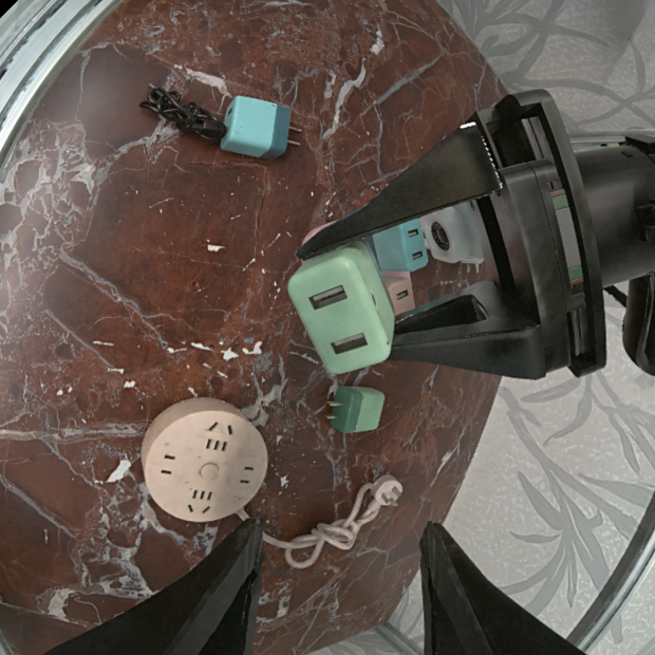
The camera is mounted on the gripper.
Operator: From this vantage point, how far off is the beige power cord seen at (388, 486)? Answer in a sentence.
Robot: Along the camera's viewing axis, the beige power cord seen at (388, 486) is 13.9 in out.
Operator: Given 4 in, is the spot at pixel (43, 500) nearer the camera than that?
Robot: No
Operator: What's the camera's distance to the beige round power strip seen at (207, 450)? Answer in a sentence.
Robot: From the lens, the beige round power strip seen at (207, 450) is about 8.6 in away.
Operator: So is the blue plug seen at (272, 128) further from the camera than 20 in, would you say?
Robot: No
Operator: The bundled black cable seen at (166, 100) and the green plug seen at (356, 410): which is further from the camera? Answer in a sentence.
Robot: Of the bundled black cable seen at (166, 100) and the green plug seen at (356, 410), the more distant from the viewpoint is the green plug.
